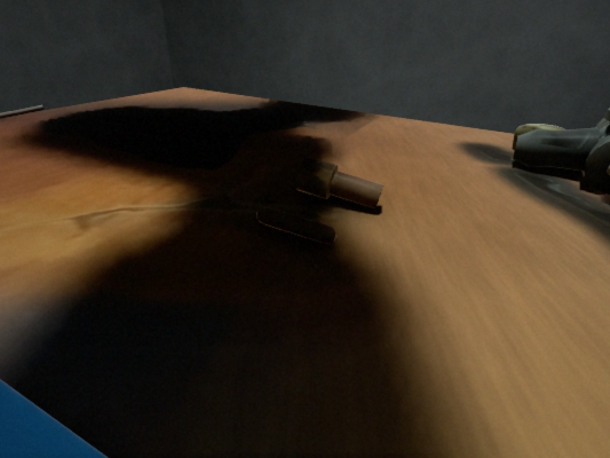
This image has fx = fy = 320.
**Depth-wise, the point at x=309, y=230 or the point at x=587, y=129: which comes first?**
the point at x=309, y=230

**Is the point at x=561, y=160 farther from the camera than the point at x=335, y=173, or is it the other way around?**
Looks like the point at x=561, y=160.

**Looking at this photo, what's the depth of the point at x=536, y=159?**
Maybe 6.7 in.

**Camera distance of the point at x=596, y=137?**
It's roughly 6.2 in from the lens.

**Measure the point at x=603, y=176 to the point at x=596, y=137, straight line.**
Straight line: 0.8 in.

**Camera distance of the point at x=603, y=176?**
Approximately 5.9 in.

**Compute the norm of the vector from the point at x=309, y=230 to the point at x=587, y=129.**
6.0 in

